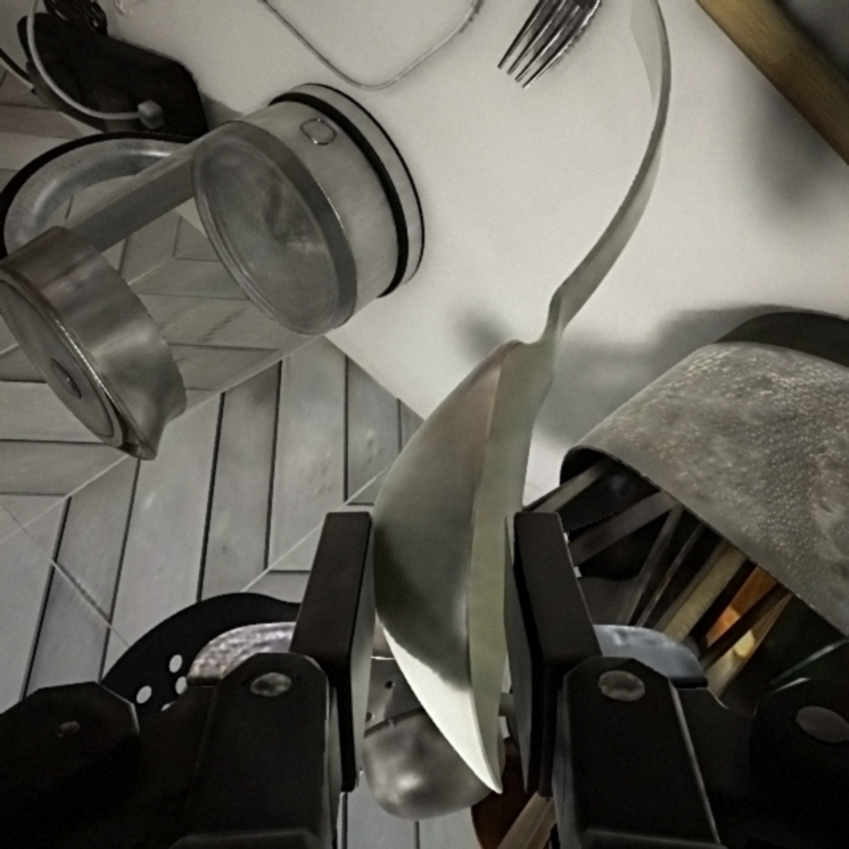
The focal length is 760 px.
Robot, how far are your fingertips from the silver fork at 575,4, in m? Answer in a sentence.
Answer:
From the fingertips, the distance to the silver fork at 575,4 comes to 0.315 m.
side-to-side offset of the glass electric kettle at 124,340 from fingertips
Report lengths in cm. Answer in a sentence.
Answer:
The side offset from the fingertips to the glass electric kettle at 124,340 works out to 16.1 cm left.
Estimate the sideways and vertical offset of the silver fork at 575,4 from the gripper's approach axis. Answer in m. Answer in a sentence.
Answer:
The alignment correction needed for the silver fork at 575,4 in the gripper frame is 0.067 m right and 0.115 m up.
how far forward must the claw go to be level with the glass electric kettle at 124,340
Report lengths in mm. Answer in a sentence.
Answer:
The forward offset of the glass electric kettle at 124,340 from the gripper's fingertips along the gripper's axis is 282 mm.
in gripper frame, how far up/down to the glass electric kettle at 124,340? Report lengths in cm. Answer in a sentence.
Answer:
In the tool frame, the vertical correction needed to align with the glass electric kettle at 124,340 is 4.2 cm down.
